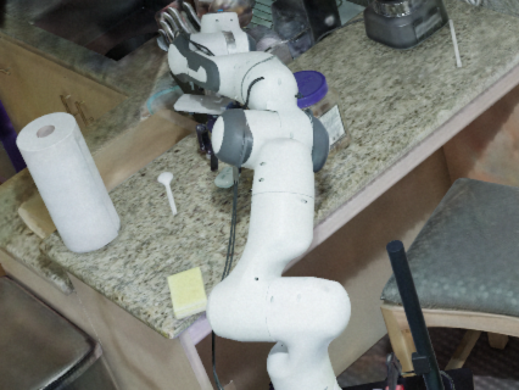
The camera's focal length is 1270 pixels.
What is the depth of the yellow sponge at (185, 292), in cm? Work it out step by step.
True span ≈ 7.0 cm
Edge pixels: (170, 296), (204, 289)
Span in the image = √((204 − 170)² + (296 − 289)²) = 35 px
Depth = focal length × true span ÷ span in the image = 1270 × 7.0 ÷ 35 = 254.0 cm
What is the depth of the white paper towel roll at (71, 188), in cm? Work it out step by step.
True span ≈ 30.8 cm
Edge pixels: (39, 117), (98, 248)
Span in the image = √((98 − 39)² + (248 − 117)²) = 144 px
Depth = focal length × true span ÷ span in the image = 1270 × 30.8 ÷ 144 = 271.6 cm
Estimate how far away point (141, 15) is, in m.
4.215
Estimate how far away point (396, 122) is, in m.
2.845
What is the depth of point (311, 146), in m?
2.304
